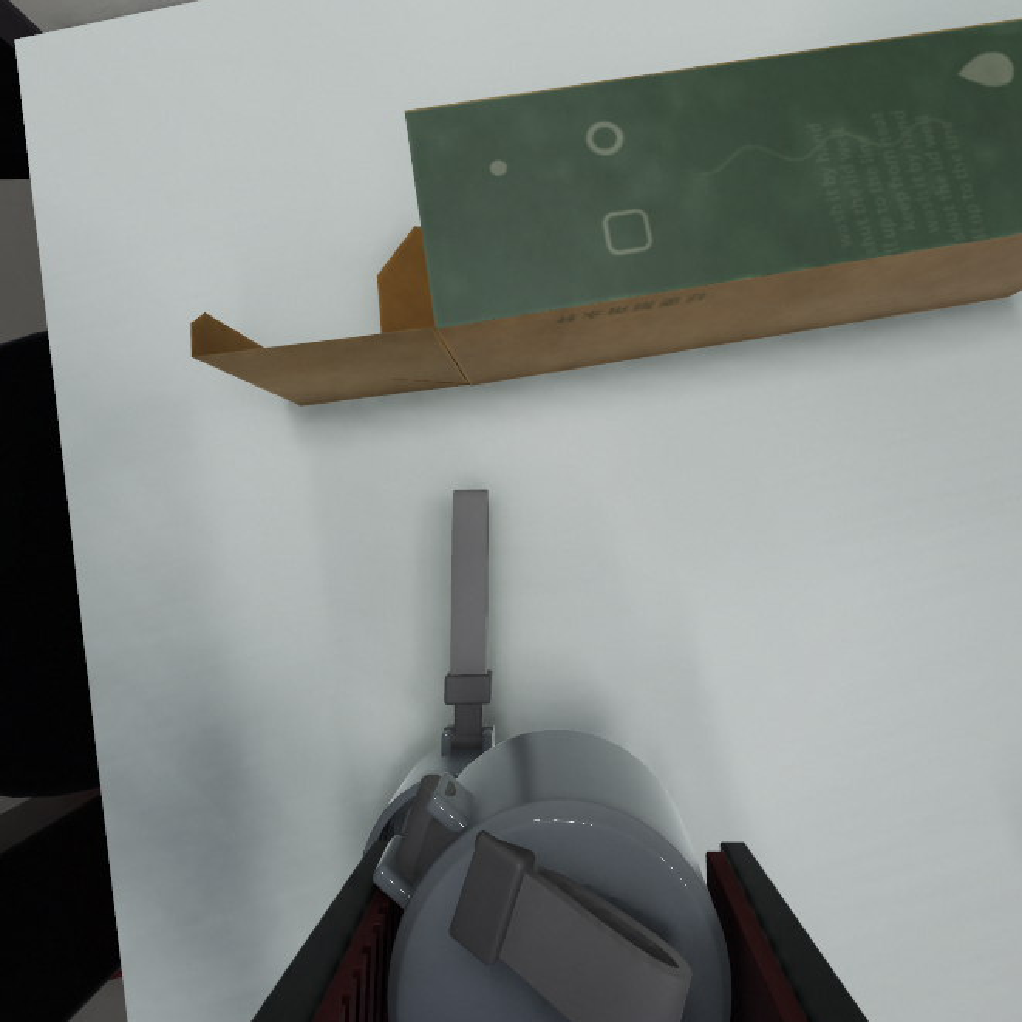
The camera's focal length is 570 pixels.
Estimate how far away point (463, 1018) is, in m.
0.083
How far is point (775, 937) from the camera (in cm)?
8.0
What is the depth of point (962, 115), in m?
0.156
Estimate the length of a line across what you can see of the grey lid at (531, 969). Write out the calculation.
Real span ≈ 5.1 cm
Opposite edges: (388, 1017), (715, 908)
Apparent span = √((715 − 388)² + (1017 − 908)²) = 345 px
